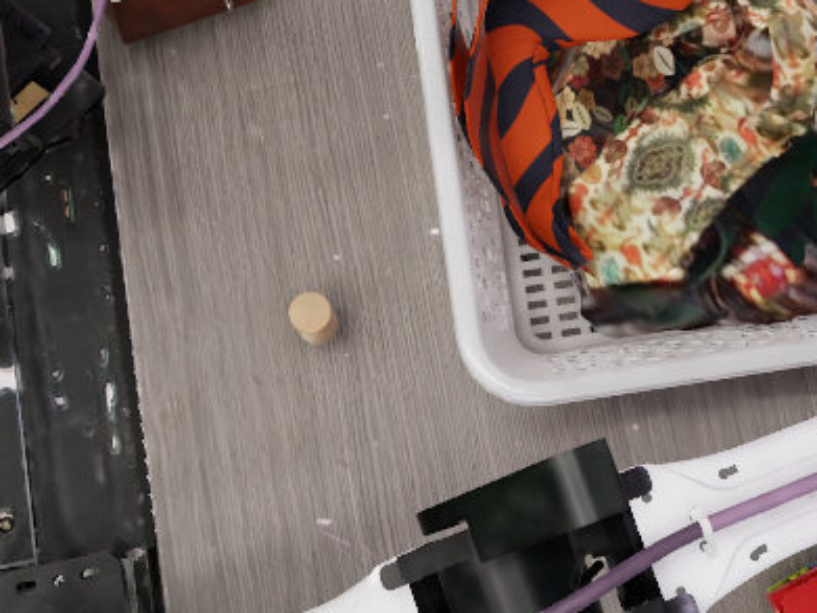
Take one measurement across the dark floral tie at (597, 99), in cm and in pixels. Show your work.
Physical size ≈ 4.9 cm
Edge pixels: (566, 69), (624, 126)
Apparent size = sqrt((624 - 566)^2 + (126 - 69)^2) = 81 px
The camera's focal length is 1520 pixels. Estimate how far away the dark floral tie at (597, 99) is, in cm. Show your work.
Depth = focal length * physical size / apparent size = 1520 * 4.9 / 81 = 92.0 cm
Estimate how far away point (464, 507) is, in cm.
63.1
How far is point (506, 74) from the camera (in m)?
0.900
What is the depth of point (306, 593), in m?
0.894
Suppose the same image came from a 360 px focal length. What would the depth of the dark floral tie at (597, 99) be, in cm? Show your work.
Depth = focal length * physical size / apparent size = 360 * 4.9 / 81 = 21.8 cm
